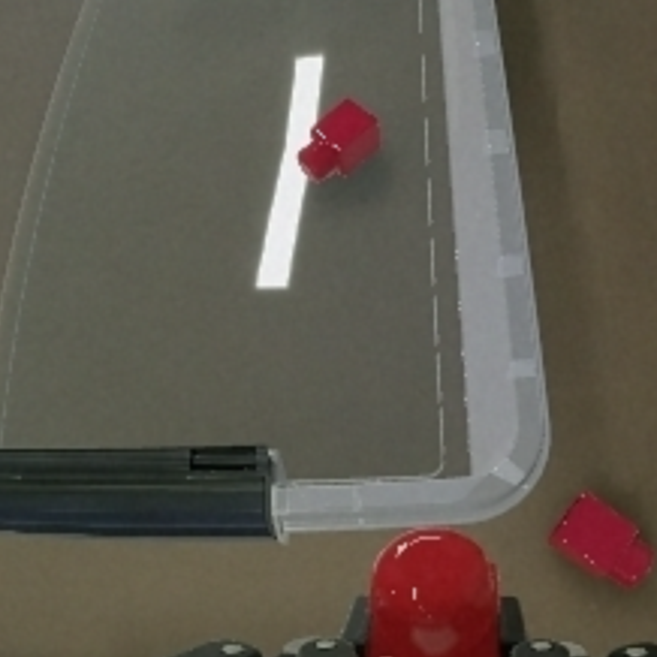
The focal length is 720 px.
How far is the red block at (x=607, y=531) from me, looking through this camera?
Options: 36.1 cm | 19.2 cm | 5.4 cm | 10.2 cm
36.1 cm
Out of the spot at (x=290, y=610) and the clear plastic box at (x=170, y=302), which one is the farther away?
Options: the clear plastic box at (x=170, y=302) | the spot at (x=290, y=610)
the clear plastic box at (x=170, y=302)
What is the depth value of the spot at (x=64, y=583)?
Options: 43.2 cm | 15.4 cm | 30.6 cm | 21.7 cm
43.2 cm
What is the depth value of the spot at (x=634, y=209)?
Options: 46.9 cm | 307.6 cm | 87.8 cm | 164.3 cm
46.9 cm
